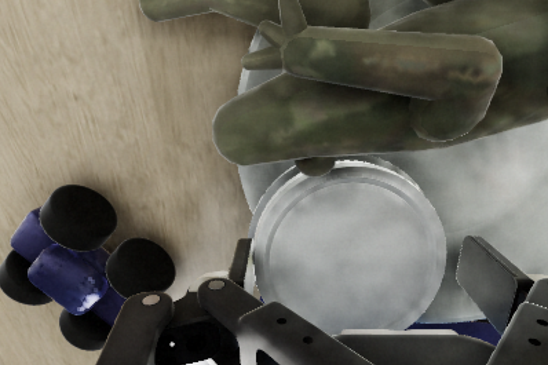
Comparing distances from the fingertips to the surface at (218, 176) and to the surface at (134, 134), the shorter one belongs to the surface at (218, 176).
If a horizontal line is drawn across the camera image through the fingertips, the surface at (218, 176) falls above it.
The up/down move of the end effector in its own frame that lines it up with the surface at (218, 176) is 25 mm up.
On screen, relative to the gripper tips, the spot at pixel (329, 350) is lower.
